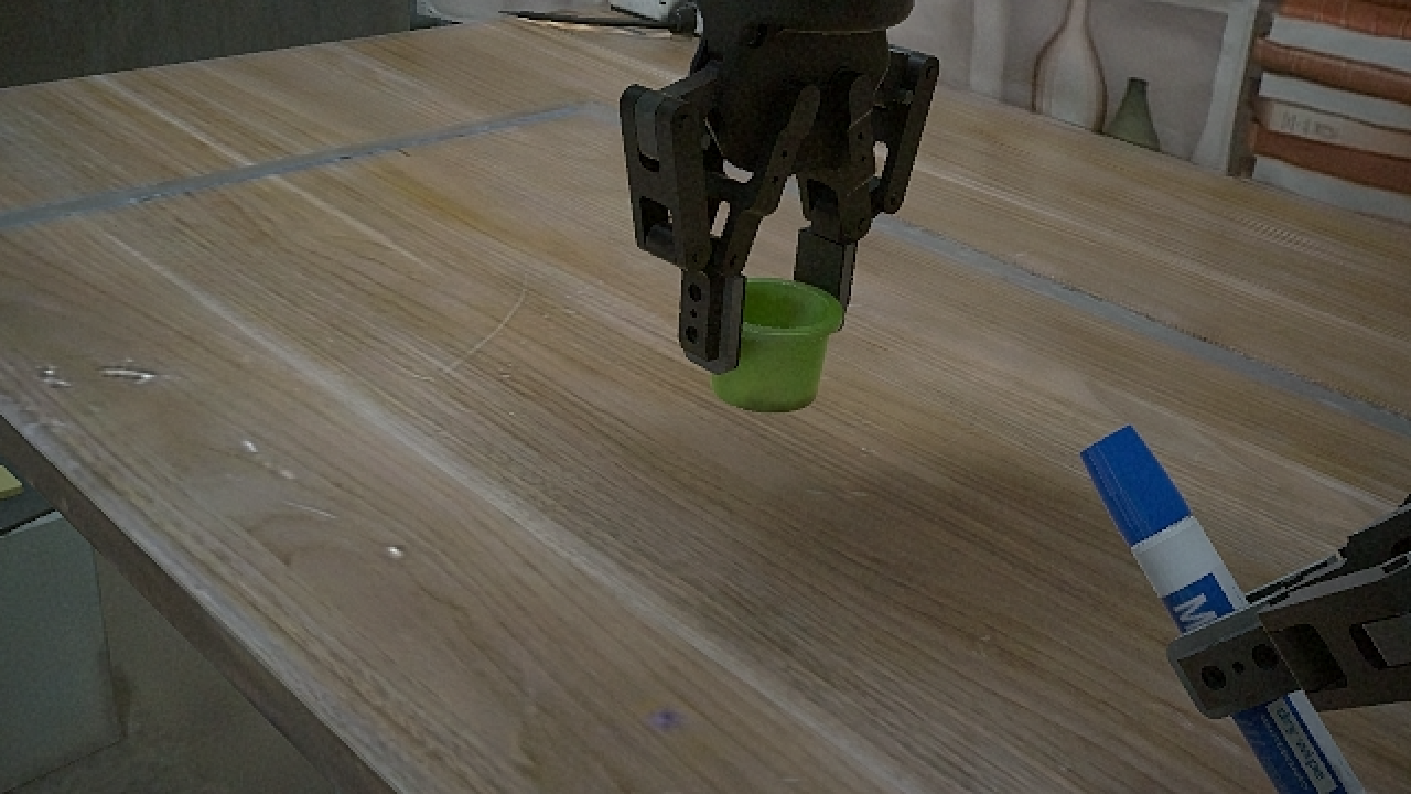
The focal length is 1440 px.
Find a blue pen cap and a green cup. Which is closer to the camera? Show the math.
Blue pen cap: at (1132, 486), depth ≈ 37.1 cm
Green cup: at (779, 307), depth ≈ 54.7 cm
Compare the depths: 37.1 < 54.7
Closer to the camera: blue pen cap
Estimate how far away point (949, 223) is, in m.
0.834
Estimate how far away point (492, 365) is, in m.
0.635
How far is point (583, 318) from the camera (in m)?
0.684
